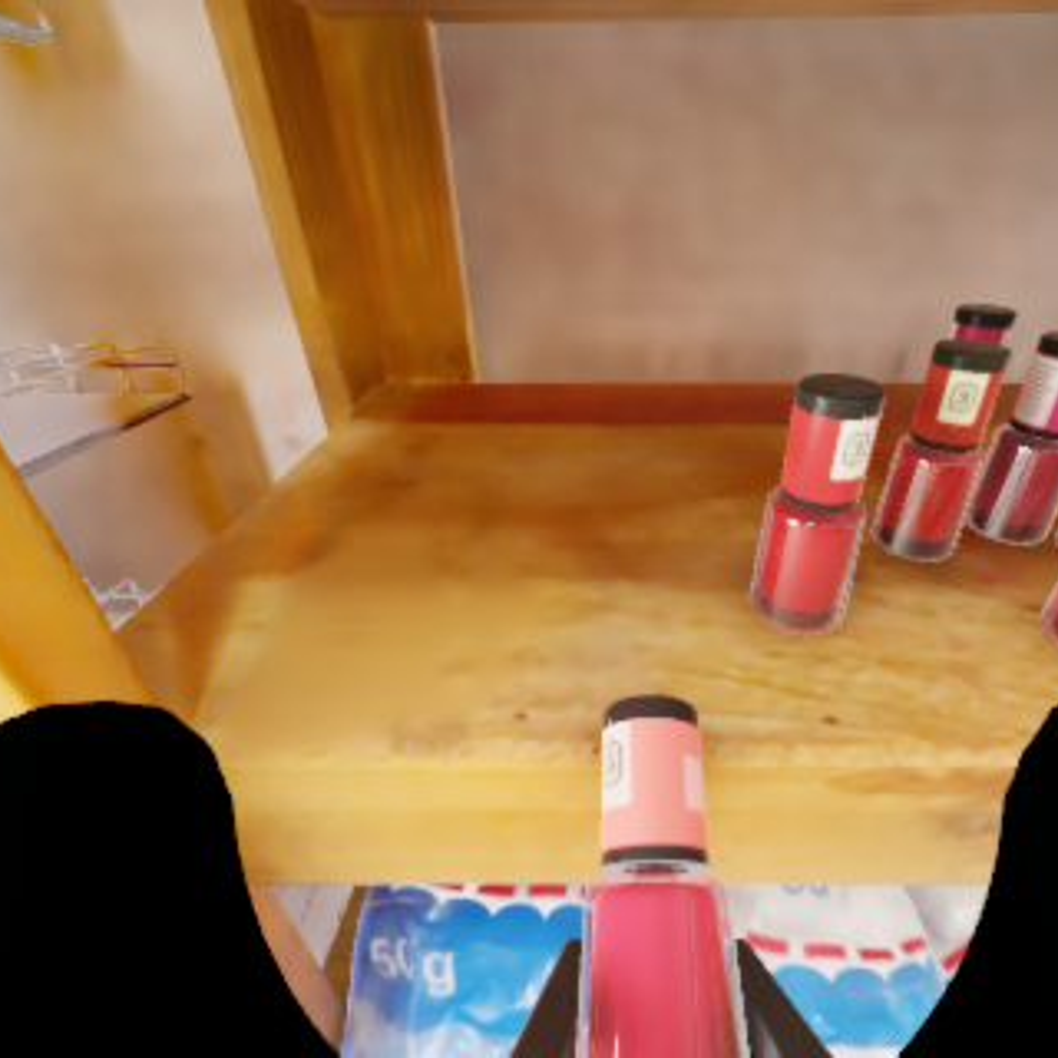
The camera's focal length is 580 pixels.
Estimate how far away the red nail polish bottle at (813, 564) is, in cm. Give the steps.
True size ≈ 2.7 cm
Edges: (757, 553), (852, 572)
Apparent size = √((852 − 757)² + (572 − 553)²) = 97 px
Depth = focal length × true size / apparent size = 580 × 2.7 / 97 = 16.1 cm
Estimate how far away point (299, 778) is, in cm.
13.9
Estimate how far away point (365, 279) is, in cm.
37.4
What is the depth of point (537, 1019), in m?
0.09
